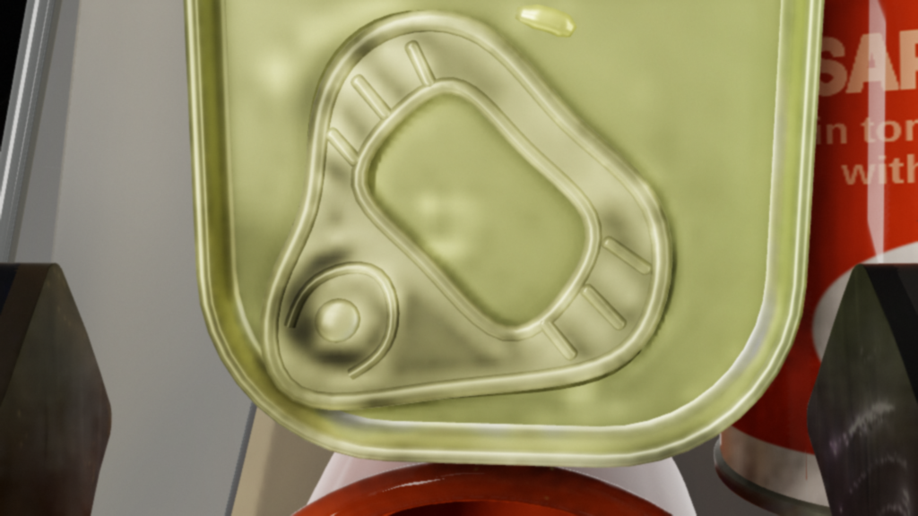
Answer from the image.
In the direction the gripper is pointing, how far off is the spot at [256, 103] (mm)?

About 15 millimetres

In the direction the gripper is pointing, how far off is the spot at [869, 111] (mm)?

About 37 millimetres

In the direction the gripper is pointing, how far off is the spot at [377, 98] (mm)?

About 13 millimetres

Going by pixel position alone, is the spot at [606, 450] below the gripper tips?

Yes

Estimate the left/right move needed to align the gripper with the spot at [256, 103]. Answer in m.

0.019 metres to the left

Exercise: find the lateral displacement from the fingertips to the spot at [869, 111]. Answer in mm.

49 millimetres to the right

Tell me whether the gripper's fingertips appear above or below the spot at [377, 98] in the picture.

Below

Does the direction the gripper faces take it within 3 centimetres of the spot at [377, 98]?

Yes

